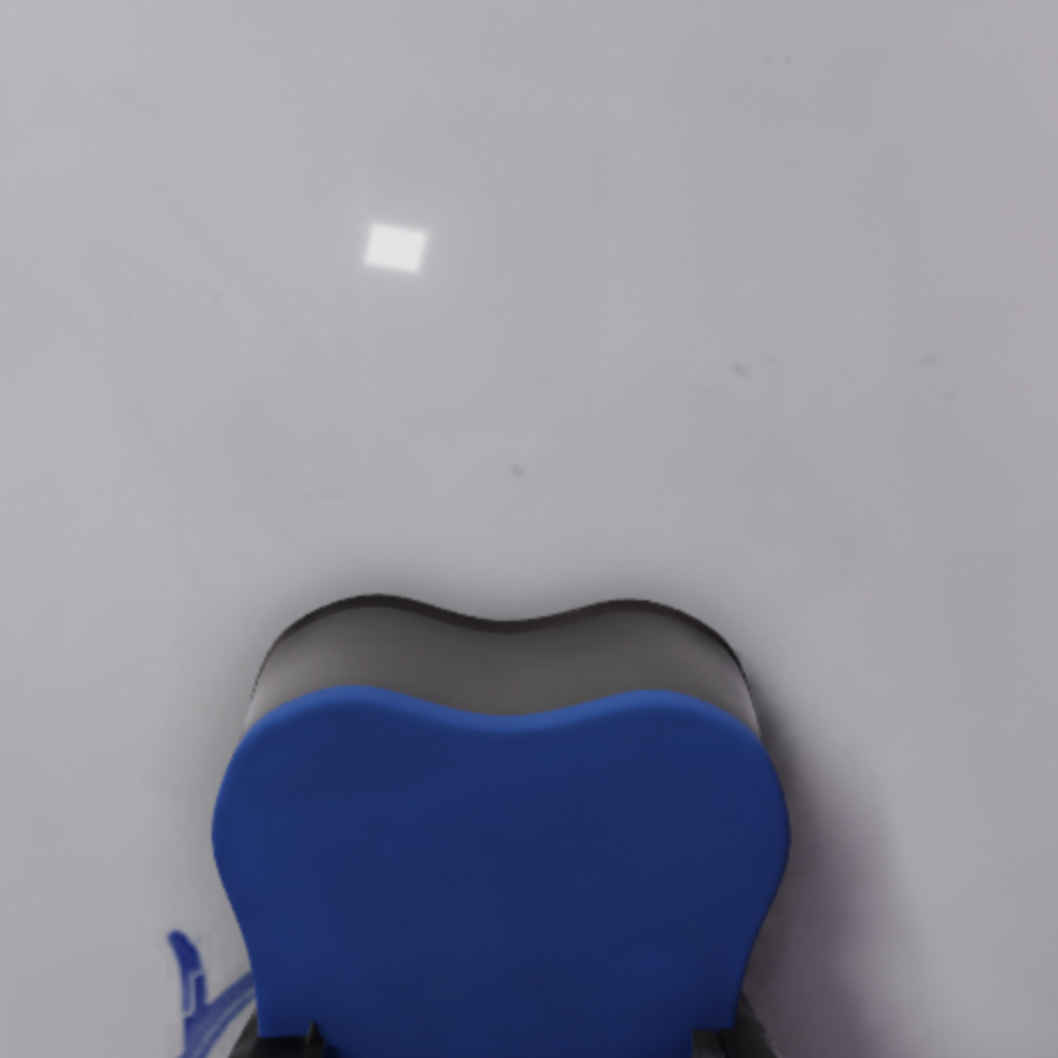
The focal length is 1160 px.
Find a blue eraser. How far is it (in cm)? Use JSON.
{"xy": [504, 964], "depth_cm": 8.1}
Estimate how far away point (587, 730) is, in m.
0.077
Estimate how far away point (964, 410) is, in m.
0.091
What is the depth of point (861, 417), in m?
0.091
